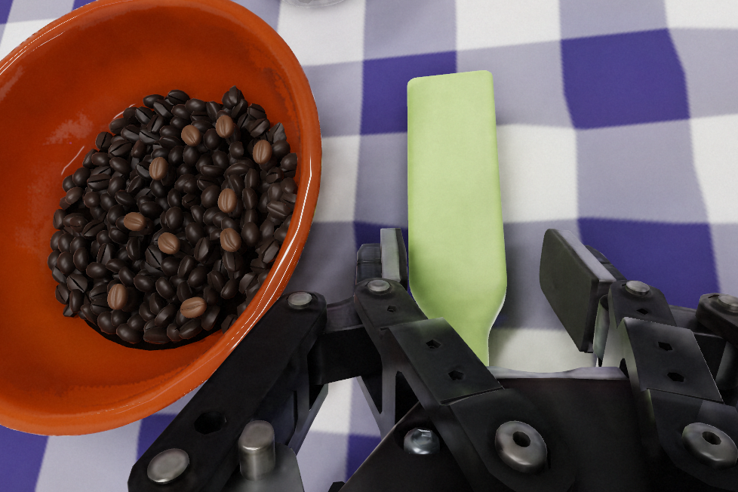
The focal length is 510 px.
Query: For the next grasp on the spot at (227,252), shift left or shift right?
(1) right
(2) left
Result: 2
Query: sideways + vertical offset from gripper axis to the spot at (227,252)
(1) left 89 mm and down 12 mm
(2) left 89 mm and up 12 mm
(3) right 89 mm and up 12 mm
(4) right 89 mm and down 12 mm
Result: 1
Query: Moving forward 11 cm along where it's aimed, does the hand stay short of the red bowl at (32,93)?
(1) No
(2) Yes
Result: 1
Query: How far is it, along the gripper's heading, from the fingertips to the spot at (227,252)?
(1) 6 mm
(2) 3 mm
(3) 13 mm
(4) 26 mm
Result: 4
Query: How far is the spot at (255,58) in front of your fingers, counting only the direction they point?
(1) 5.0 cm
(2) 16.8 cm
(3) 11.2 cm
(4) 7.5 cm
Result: 1
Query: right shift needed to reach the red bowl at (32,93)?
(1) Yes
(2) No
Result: 2
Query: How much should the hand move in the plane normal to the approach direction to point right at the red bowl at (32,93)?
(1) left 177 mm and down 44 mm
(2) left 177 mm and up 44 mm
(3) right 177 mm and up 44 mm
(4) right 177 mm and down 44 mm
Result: 2
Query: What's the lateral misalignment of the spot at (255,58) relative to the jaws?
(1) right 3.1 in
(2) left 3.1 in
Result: 2
